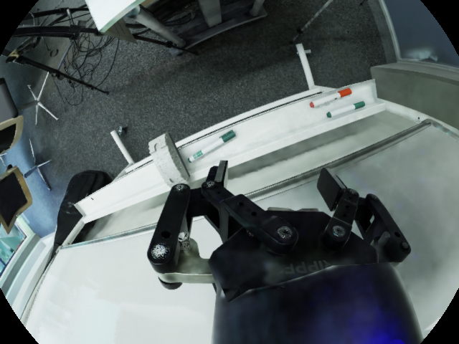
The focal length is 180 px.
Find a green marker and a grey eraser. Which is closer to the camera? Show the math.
Green marker: at (191, 158), depth ≈ 46.2 cm
Grey eraser: at (168, 147), depth ≈ 40.3 cm
Depths: 40.3 < 46.2
Answer: grey eraser
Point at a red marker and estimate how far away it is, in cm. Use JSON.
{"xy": [314, 104], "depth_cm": 38.6}
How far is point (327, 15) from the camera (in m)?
0.69
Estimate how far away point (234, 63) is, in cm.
90.1
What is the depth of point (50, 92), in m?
0.86
